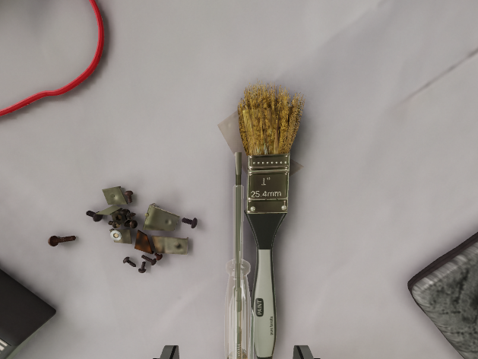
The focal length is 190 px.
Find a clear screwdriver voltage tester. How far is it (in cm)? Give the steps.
Pixel: (241, 345)
Edges: (225, 265), (249, 265)
Span in the image = 249 - 225 = 24 px
True span ≈ 1.6 cm
Depth = focal length * true span / span in the image = 190 * 1.6 / 24 = 12.7 cm
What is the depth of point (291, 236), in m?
0.133
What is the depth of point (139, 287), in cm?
14.2
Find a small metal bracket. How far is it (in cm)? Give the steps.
Pixel: (159, 223)
Edges: (144, 214), (174, 229)
Span in the image = sqrt((174 - 144)^2 + (229 - 214)^2) = 34 px
True span ≈ 2.2 cm
Depth = focal length * true span / span in the image = 190 * 2.2 / 34 = 12.3 cm
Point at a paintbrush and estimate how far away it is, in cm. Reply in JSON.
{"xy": [267, 168], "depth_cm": 11.0}
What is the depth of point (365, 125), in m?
0.118
